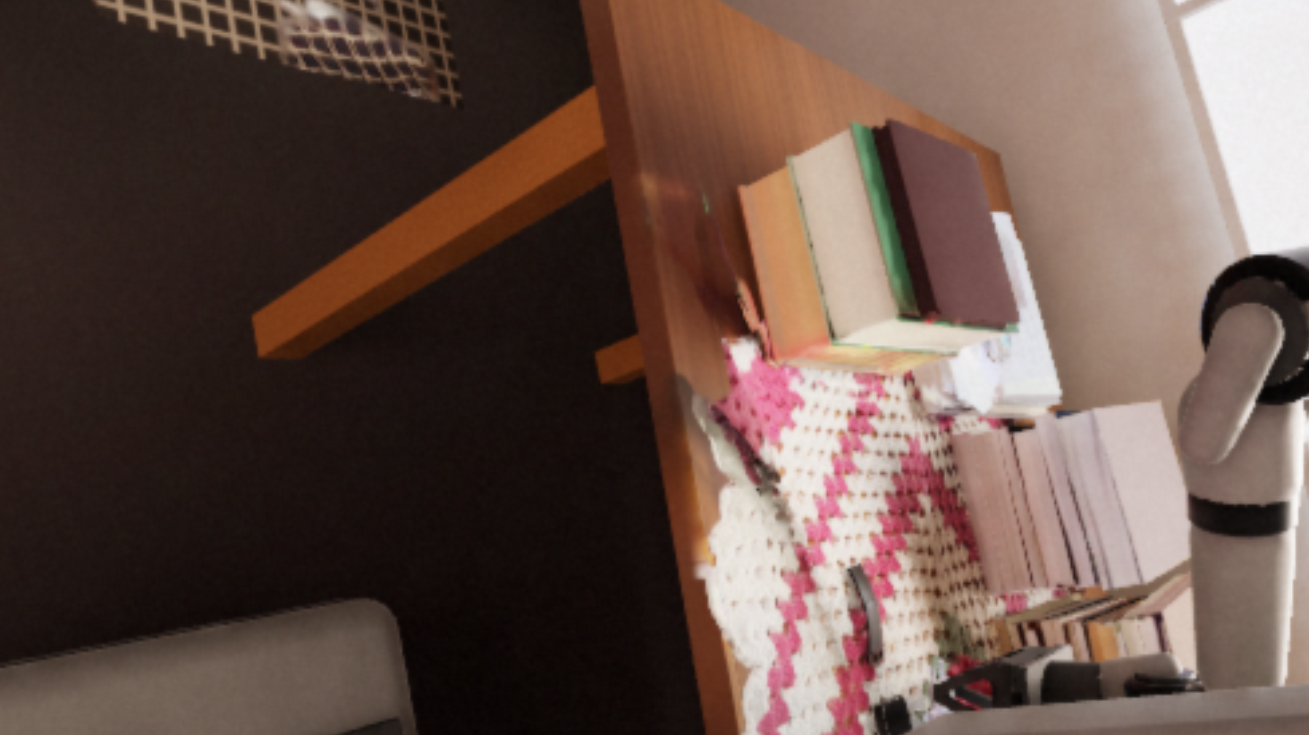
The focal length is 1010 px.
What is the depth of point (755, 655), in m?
0.75
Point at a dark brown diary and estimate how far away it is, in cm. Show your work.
Position in the image: (945, 210)
Edges: (918, 129), (972, 326)
Size in the image = √((972 − 918)² + (326 − 129)²) = 204 px
Physical size ≈ 17.2 cm
Distance = focal length × physical size / size in the image = 1010 × 17.2 / 204 = 85.2 cm
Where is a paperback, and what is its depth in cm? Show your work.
Position in the image: (1149, 497)
Edges: (1107, 407), (1154, 579)
Size in the image = √((1154 − 1107)² + (579 − 407)²) = 178 px
Physical size ≈ 17.1 cm
Distance = focal length × physical size / size in the image = 1010 × 17.1 / 178 = 97.0 cm
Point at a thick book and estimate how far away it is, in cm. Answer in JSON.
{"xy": [875, 299], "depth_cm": 78.9}
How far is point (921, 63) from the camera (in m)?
1.59
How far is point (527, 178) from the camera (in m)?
0.99
